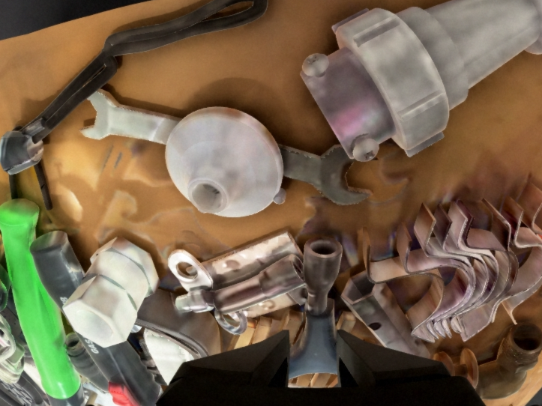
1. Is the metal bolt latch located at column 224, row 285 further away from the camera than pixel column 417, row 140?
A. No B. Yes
B. Yes
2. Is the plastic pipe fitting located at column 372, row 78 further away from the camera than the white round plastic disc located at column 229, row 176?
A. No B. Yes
A. No
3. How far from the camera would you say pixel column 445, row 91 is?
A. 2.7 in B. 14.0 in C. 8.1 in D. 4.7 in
A. 2.7 in
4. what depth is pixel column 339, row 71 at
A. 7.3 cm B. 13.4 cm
A. 7.3 cm
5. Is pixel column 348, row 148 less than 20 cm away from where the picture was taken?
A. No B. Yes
B. Yes
